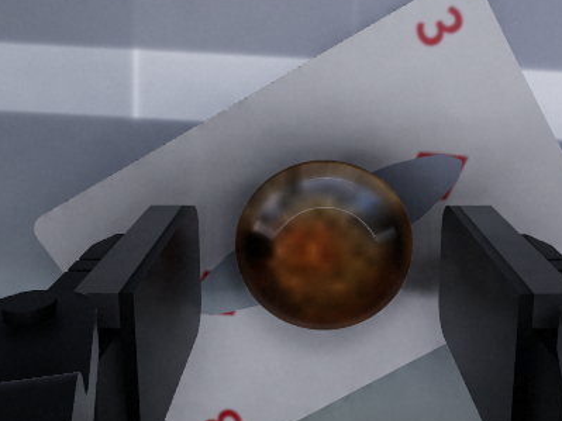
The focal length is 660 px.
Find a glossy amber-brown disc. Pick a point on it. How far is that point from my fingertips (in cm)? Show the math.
Where the fingertips would meet: at (321, 275), depth ≈ 10.3 cm
Glossy amber-brown disc: at (338, 247), depth ≈ 10.6 cm
Forward = object depth - fingertip depth = 10.6 - 10.3 = 0.3 cm
Right of the fingertips ≈ 0.3 cm
Down from the fingertips ≈ -0.4 cm
Distance = √(forward² + right² + down²) = √(0.3² + 0.3² + (-0.4)²) = 0.6 cm
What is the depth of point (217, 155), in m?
0.114
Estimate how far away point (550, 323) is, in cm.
7.1
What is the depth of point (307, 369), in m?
0.122
